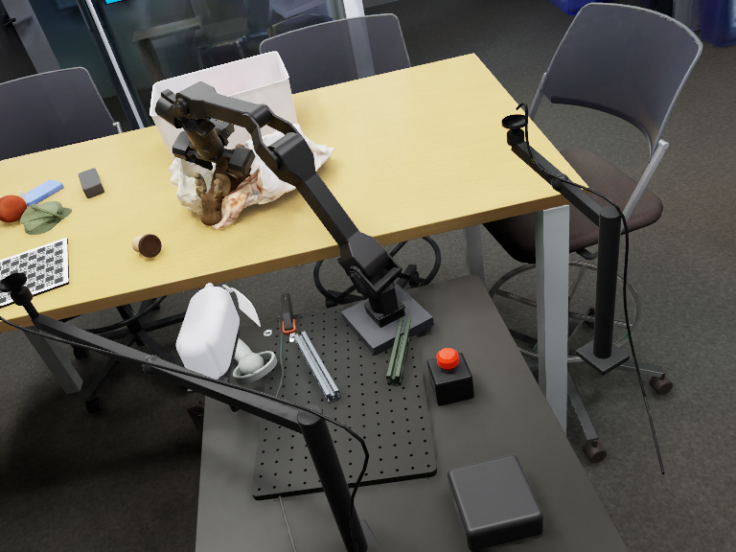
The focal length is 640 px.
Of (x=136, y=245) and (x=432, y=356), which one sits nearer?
(x=432, y=356)

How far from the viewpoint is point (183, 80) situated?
1925 mm

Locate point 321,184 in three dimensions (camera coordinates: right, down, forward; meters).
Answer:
(-0.088, -0.174, 1.218)

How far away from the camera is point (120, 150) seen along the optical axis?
6.477 feet

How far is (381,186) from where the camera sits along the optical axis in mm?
1515

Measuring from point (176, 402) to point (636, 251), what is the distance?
78.53 inches

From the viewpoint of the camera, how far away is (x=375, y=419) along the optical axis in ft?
3.700

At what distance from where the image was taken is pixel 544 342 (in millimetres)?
1615

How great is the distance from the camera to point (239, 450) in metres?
1.138

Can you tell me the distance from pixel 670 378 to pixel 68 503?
210.6 cm

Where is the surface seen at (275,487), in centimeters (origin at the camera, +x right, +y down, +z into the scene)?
(-15.2, 34.7, 105.1)

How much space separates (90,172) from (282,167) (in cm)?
88.8

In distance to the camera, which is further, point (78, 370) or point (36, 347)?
point (78, 370)

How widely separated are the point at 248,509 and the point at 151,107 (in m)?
1.162

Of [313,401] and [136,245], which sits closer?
[313,401]

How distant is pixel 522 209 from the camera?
1366mm

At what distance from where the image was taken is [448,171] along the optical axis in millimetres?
1515
